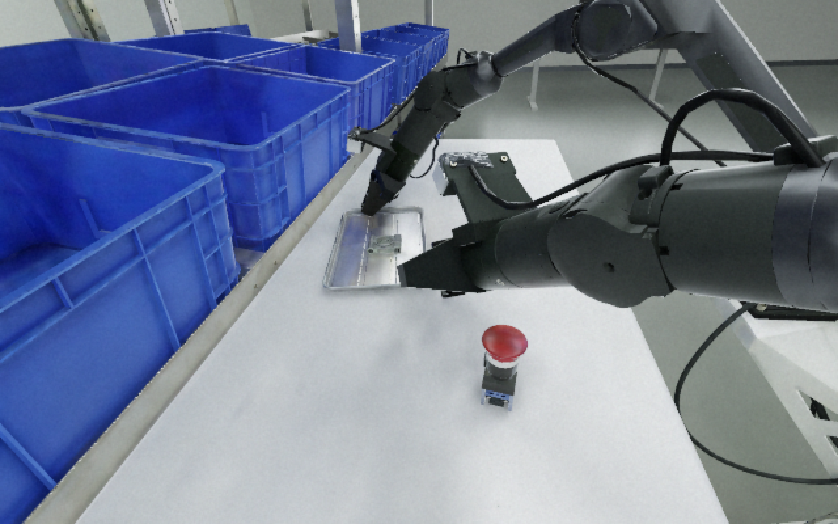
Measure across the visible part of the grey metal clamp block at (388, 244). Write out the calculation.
Actual size ≈ 5.2 cm
Edges: (368, 244), (401, 244)
Apparent size = 401 - 368 = 33 px
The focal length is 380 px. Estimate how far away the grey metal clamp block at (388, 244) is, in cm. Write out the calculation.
Depth = focal length * actual size / apparent size = 380 * 5.2 / 33 = 59.9 cm
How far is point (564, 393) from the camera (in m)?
0.37
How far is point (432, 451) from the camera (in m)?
0.33
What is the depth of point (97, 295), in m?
0.29
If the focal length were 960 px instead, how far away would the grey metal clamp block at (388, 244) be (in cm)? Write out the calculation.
Depth = focal length * actual size / apparent size = 960 * 5.2 / 33 = 151.3 cm
